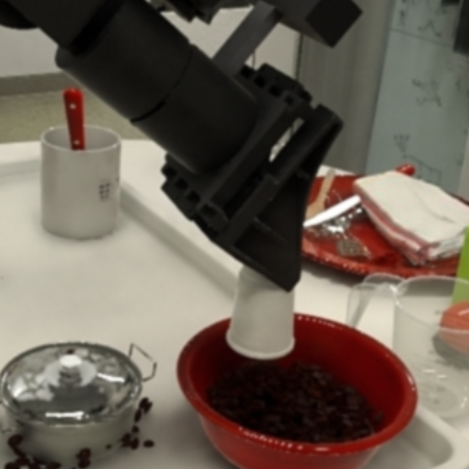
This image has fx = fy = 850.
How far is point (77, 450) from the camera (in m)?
0.554
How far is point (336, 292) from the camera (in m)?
0.809
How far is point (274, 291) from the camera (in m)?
0.538
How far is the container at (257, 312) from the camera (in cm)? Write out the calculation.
True size ≈ 4.0 cm
Edges: (233, 308), (293, 320)
Size in pixels = √((293 - 233)² + (320 - 308)²) = 61 px
Distance = focal length · true size / size in pixels = 850 · 4.0 / 61 = 55.7 cm
